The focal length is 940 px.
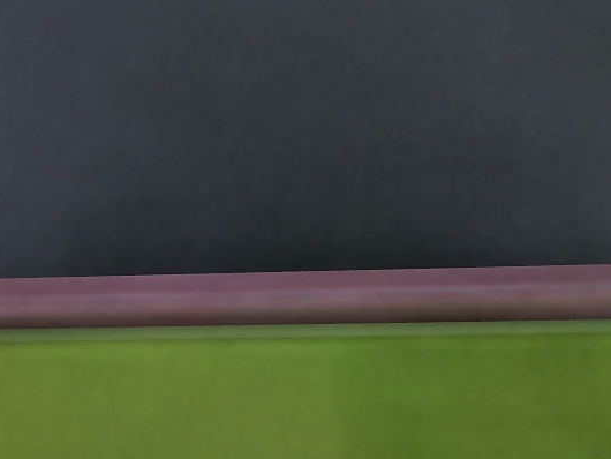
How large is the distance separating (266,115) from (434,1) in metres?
0.03

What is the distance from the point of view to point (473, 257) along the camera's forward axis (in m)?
0.12

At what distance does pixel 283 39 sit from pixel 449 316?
64 millimetres

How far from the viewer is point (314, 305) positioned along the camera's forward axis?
7.0 centimetres

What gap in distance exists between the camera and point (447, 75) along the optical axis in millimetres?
124

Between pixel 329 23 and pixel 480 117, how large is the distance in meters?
0.02

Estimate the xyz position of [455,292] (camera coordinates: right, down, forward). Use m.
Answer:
(0.011, 0.005, 0.070)

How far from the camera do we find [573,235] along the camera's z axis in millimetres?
124

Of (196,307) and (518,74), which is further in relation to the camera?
(518,74)

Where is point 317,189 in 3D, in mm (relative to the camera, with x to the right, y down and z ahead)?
(2, -5, 124)

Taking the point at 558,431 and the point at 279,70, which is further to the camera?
the point at 279,70

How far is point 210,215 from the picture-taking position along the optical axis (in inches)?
4.91

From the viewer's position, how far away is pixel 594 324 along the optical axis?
6.3cm

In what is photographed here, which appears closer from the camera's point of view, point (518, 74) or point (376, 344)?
point (376, 344)

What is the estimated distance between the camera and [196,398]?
5.7 cm

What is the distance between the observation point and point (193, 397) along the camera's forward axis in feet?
0.19

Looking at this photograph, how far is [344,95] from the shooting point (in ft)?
0.41

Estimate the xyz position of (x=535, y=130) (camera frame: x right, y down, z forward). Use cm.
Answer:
(3.0, -1.3, 12.4)

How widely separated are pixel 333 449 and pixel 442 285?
0.02 metres
